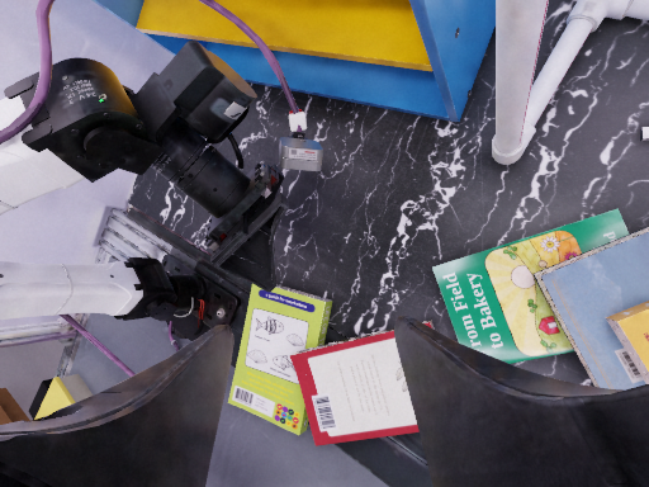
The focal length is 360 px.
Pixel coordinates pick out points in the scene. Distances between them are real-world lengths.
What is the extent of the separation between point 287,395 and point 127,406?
49.6 centimetres

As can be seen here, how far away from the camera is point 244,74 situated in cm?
63.3

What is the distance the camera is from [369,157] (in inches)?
20.81

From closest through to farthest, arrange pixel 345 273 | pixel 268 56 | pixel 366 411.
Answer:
pixel 268 56, pixel 366 411, pixel 345 273

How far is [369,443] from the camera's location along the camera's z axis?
495mm

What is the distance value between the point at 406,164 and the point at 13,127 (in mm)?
418

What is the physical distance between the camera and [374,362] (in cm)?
47.4

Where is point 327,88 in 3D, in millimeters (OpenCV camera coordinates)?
(5, -240, 555)

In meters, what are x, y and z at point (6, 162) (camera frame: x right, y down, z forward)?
(-0.226, -0.057, 0.256)

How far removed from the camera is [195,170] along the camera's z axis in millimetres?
348

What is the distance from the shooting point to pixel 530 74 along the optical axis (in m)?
0.25

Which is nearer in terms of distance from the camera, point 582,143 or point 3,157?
point 3,157

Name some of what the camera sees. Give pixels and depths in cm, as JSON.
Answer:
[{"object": "book", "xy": [619, 261], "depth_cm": 34.9}, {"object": "white pipe stand", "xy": [521, 38], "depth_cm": 20.3}]

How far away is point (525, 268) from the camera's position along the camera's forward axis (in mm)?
406

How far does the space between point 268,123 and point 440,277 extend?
0.39m

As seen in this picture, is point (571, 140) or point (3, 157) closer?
point (3, 157)

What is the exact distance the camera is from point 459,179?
0.47 meters

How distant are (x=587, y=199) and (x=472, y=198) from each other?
12.1cm
